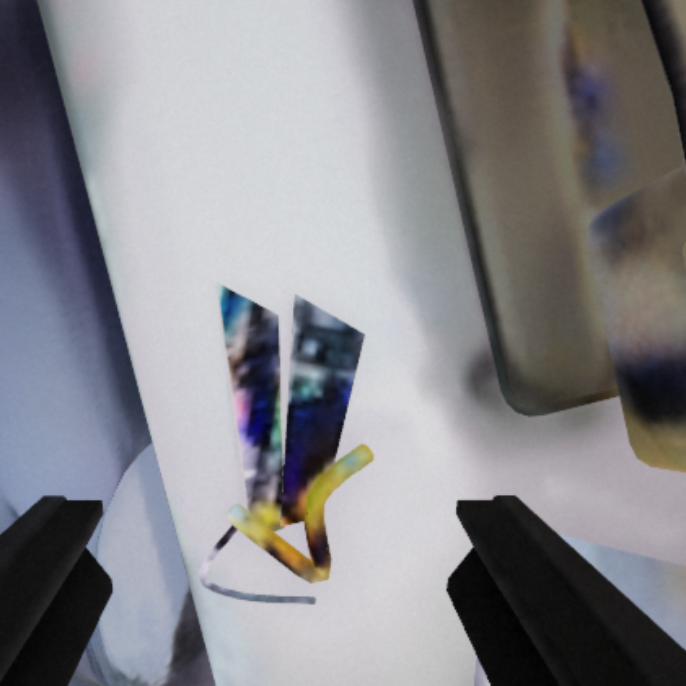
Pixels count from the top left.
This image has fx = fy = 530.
From the fingertips, the distance to the small yellow handled snips seen at (279, 491) comes to 2.1 inches.
You point straight at point (308, 421) after moving 0.4 inches to the right and 0.2 inches up.
The remaining forward travel before the fingers are even with point (308, 421) is 2.2 inches.
